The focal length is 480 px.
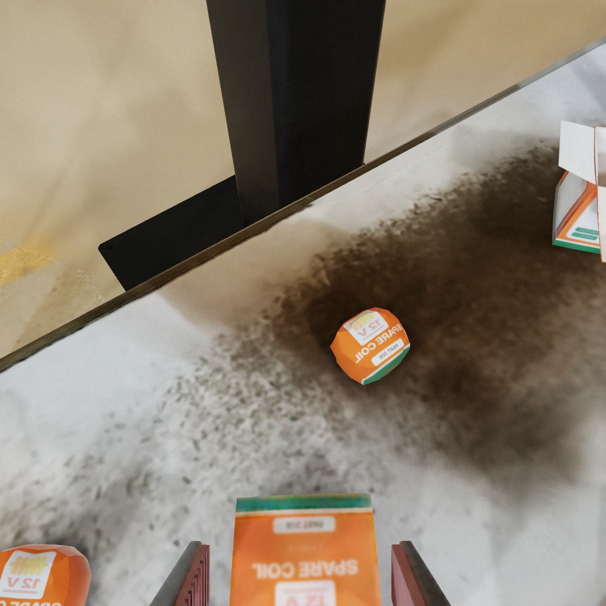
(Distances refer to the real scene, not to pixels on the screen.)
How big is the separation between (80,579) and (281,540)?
86 mm

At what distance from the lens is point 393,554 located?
16.2cm

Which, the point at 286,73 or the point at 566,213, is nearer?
the point at 566,213

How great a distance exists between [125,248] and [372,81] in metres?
0.598

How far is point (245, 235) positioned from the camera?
0.951 feet

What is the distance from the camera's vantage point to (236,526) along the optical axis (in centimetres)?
16.6

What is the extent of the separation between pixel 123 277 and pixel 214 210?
0.738ft

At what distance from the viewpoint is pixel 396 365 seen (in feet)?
0.777

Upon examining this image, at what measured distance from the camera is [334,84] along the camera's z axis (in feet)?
1.678

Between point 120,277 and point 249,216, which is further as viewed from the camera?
point 120,277

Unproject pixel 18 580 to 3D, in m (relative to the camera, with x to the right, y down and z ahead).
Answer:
(-0.104, 0.101, 0.177)

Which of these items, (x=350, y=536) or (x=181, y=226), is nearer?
(x=350, y=536)

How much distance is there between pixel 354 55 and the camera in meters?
0.500

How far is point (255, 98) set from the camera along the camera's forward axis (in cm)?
52.1

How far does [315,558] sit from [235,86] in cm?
51.5

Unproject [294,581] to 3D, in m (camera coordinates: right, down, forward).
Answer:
(-0.003, 0.090, 0.156)

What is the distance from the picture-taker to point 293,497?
171 millimetres
